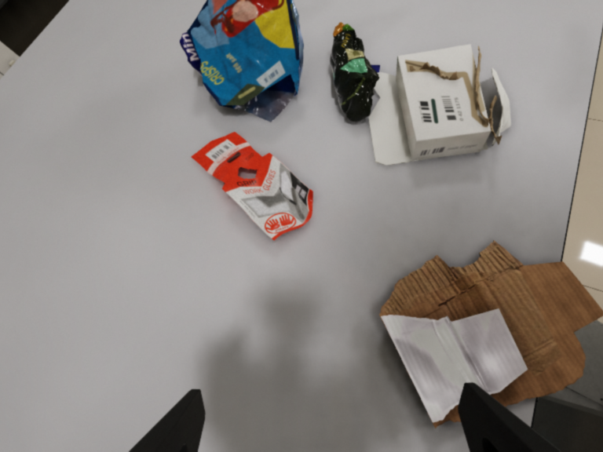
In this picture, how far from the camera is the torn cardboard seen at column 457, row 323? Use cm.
21.1 cm

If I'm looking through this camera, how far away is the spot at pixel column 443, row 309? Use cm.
23.1 cm

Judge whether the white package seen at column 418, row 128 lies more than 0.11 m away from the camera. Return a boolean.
True

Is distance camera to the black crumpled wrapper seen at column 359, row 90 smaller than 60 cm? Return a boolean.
True

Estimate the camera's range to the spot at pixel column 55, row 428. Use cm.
27.1 cm

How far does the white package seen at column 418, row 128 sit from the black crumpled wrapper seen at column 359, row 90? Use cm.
7.2 cm

